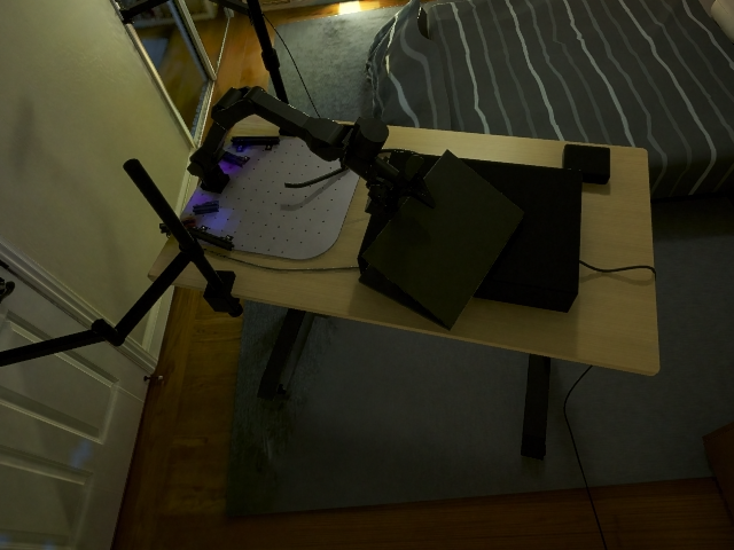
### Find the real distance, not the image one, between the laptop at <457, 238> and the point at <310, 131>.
roughly 37.7 centimeters

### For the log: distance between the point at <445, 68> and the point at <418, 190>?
roughly 177.0 centimeters

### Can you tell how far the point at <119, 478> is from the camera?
roughly 182.3 centimeters

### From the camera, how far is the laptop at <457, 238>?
roughly 98.9 centimeters

